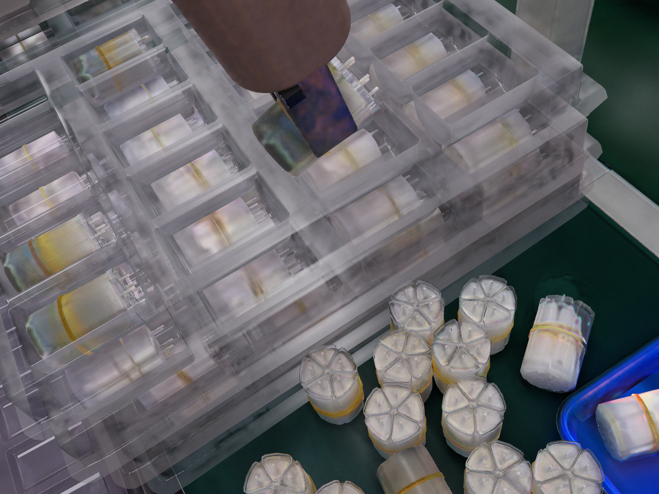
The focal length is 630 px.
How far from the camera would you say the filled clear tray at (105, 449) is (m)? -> 0.398 m
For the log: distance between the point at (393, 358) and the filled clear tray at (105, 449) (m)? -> 0.195 m
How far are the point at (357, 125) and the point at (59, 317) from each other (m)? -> 0.206 m
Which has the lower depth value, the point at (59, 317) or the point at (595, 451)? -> The point at (59, 317)
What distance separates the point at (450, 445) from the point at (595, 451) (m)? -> 0.097 m
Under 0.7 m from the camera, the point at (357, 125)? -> Yes
